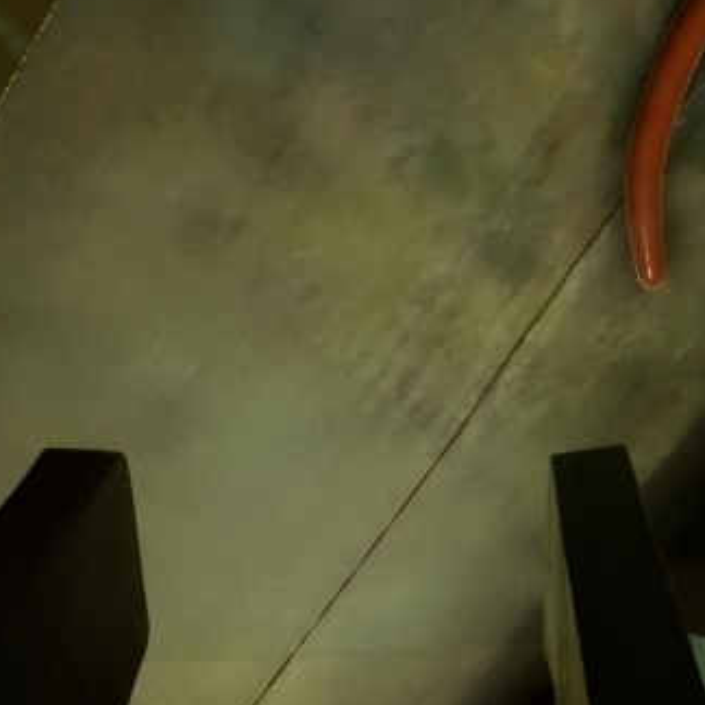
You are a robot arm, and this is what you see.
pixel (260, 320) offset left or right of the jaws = Left by 4.3 cm
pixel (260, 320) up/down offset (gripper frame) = Down by 4.9 cm
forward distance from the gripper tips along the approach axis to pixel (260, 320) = 18.1 cm
